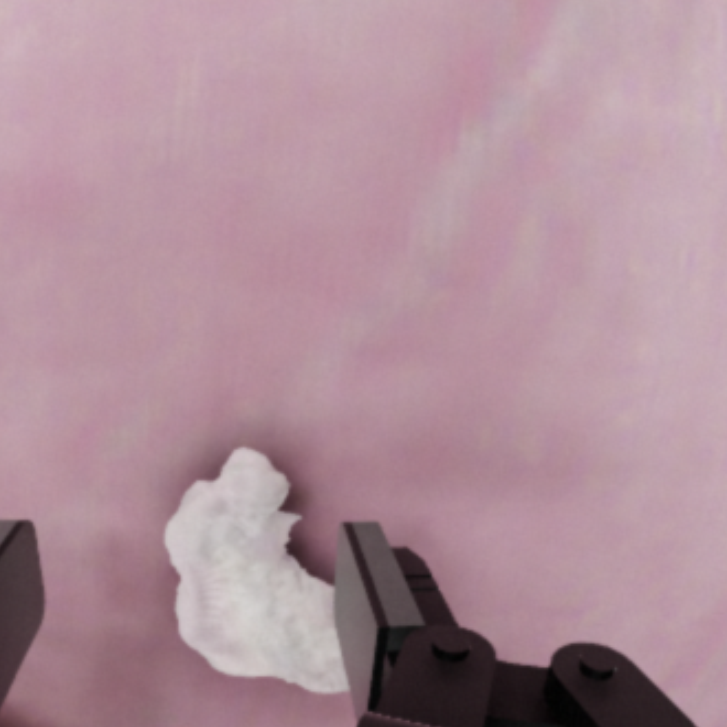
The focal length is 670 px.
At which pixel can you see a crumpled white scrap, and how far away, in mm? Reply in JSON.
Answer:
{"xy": [223, 584], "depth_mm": 128}

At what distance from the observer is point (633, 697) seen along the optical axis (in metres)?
0.069

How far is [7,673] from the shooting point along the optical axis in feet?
0.292

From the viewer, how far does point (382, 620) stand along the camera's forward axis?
0.278ft

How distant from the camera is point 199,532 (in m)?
0.125

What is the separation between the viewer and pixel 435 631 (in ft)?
0.267
